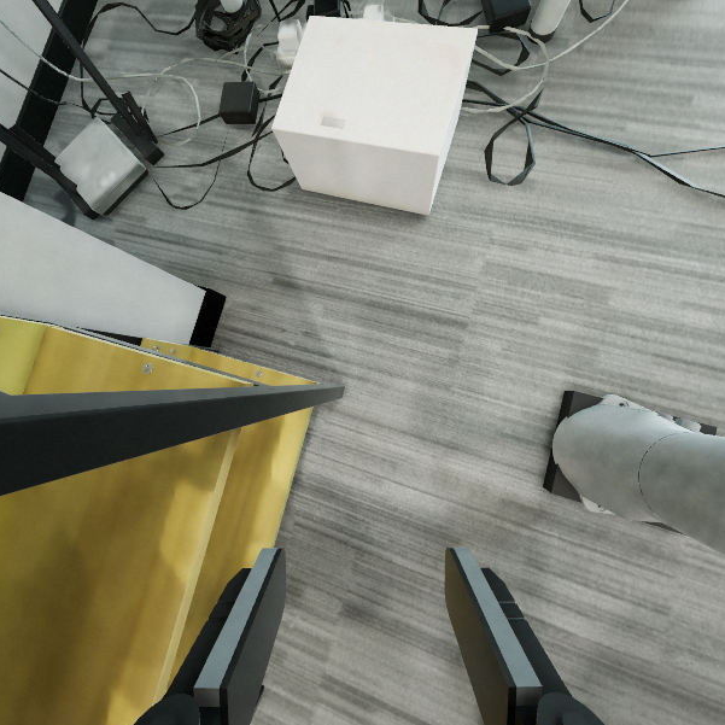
how far between the white box at (x=369, y=122) and the spot at (x=138, y=421)
Measure in inches. Answer in JSON.

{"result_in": 19.8}

Estimate how far the spot at (x=233, y=128) lies from the spot at (x=156, y=159) in the physical scene. Measure in inches. Answer in JSON.

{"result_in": 7.8}

Would you say the spot at (x=473, y=349) or the spot at (x=138, y=421) is farther from the camera? Answer in JSON.

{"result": "spot at (x=473, y=349)"}

Would you say the spot at (x=124, y=437) is behind the white box at (x=369, y=122), depth-wise, from the camera's view? Answer in JSON.

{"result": false}

Depth-wise, how much farther is the spot at (x=267, y=253) than the spot at (x=537, y=299)? Measure in inches. Answer in JSON.

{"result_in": 3.2}

